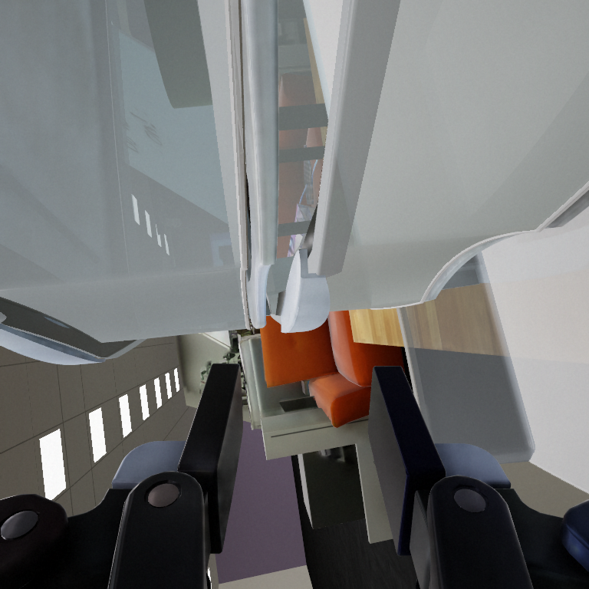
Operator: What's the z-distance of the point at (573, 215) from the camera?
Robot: 0.112 metres.
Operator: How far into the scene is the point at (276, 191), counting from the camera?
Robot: 0.079 metres.
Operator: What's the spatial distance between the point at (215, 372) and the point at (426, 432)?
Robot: 0.050 metres.
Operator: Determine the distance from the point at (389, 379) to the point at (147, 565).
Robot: 0.065 metres.
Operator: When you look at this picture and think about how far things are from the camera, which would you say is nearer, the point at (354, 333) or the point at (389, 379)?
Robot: The point at (389, 379).
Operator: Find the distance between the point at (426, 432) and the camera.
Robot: 0.086 metres.
